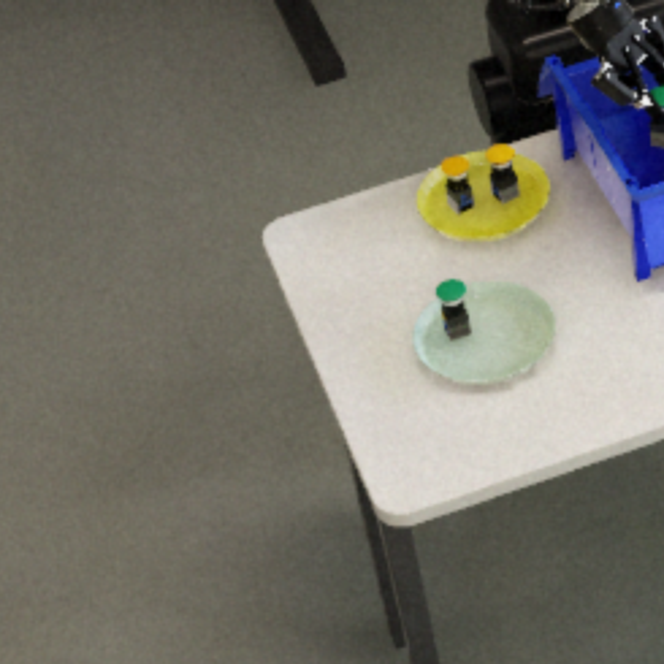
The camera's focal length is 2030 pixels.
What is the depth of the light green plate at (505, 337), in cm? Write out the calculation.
Physical size ≈ 18.8 cm
Edges: (412, 333), (554, 333)
Size in the image = 554 − 412 = 142 px
Distance = focal length × physical size / size in the image = 2030 × 18.8 / 142 = 268.8 cm
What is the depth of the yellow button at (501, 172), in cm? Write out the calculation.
Physical size ≈ 8.7 cm
Edges: (498, 144), (506, 203)
Size in the image = √((506 − 498)² + (203 − 144)²) = 60 px
Distance = focal length × physical size / size in the image = 2030 × 8.7 / 60 = 294.4 cm
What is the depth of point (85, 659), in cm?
333.6
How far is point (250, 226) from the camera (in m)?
4.053
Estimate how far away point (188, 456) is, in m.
3.628
